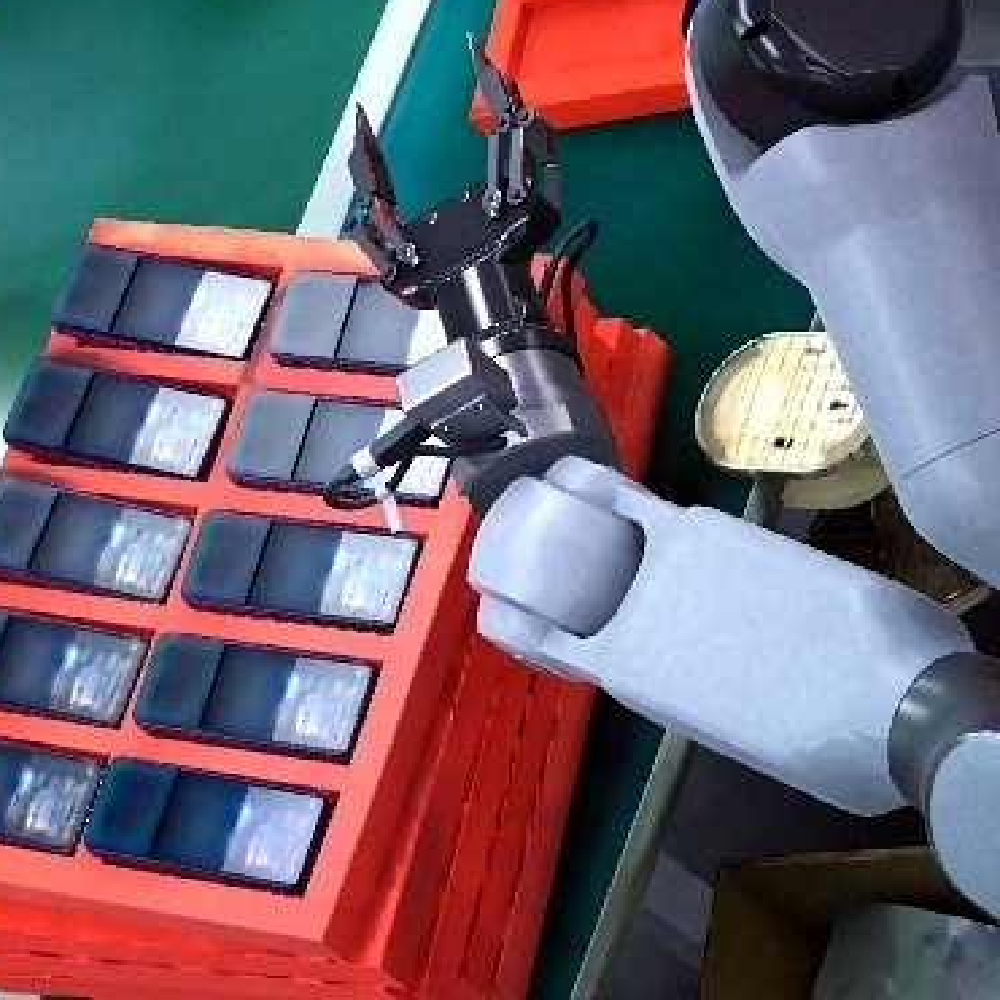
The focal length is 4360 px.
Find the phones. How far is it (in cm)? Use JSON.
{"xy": [206, 812], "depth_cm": 217.3}
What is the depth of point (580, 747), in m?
2.28
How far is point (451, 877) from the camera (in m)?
2.20
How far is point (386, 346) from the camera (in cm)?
225.4
